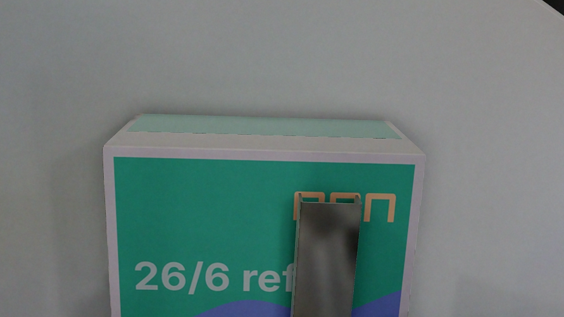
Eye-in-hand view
How far apart are the point at (x=16, y=183) and the staple strip located at (x=326, y=227) in real space, point to point?
Answer:
8.7 centimetres.
closer to camera: the point at (x=359, y=54) or the staple strip located at (x=326, y=227)?
Answer:
The staple strip located at (x=326, y=227).
Which is closer: the point at (x=451, y=115), the point at (x=157, y=283)?
Answer:
The point at (x=157, y=283).
